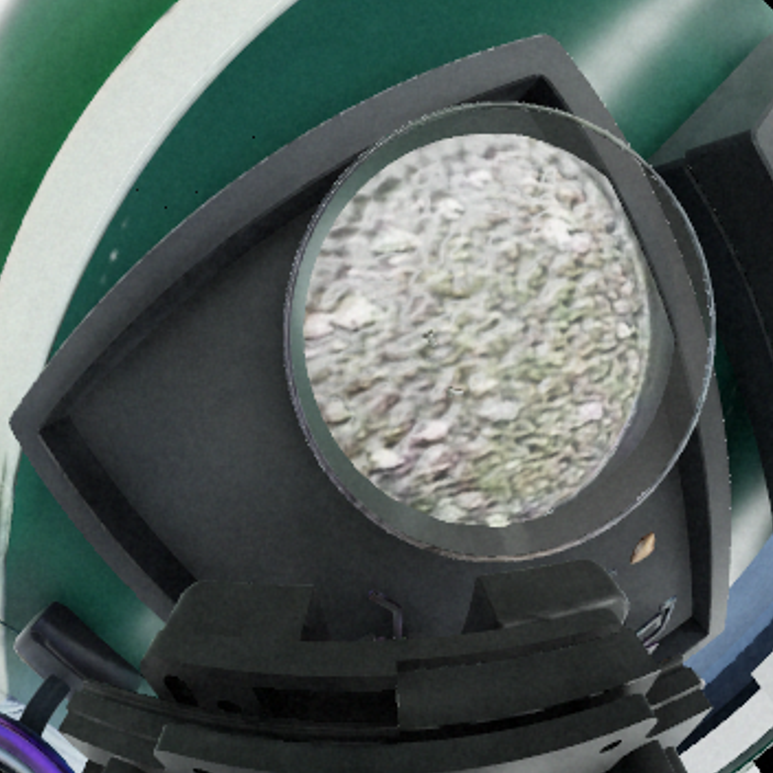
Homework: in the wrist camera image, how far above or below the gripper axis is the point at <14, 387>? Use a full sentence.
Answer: In the wrist camera image, the vertical offset of the point at <14, 387> from the gripper's pointing line is 10.6 cm up.
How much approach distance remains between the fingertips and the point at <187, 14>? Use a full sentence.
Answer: Projected onto the approach axis, the distance from the fingertips to the point at <187, 14> comes to 0.9 cm.
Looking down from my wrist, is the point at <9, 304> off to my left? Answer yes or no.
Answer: yes
